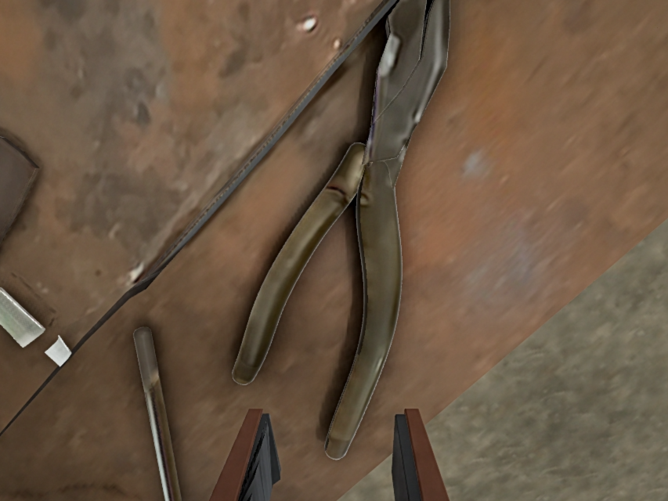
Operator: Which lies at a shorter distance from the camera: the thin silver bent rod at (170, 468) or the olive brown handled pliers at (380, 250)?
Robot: olive brown handled pliers
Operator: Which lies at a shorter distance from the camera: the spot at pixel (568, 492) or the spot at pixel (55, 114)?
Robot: spot at pixel (55, 114)
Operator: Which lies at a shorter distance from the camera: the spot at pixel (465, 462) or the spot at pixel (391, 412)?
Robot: spot at pixel (391, 412)
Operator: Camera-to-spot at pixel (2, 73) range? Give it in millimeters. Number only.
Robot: 157
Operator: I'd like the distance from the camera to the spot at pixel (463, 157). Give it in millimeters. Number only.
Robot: 158
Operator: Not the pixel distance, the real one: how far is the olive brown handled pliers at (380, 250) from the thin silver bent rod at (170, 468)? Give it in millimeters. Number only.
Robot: 160
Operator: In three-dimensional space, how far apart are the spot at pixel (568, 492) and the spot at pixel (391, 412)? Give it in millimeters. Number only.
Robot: 854
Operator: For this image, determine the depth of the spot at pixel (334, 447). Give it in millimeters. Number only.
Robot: 176
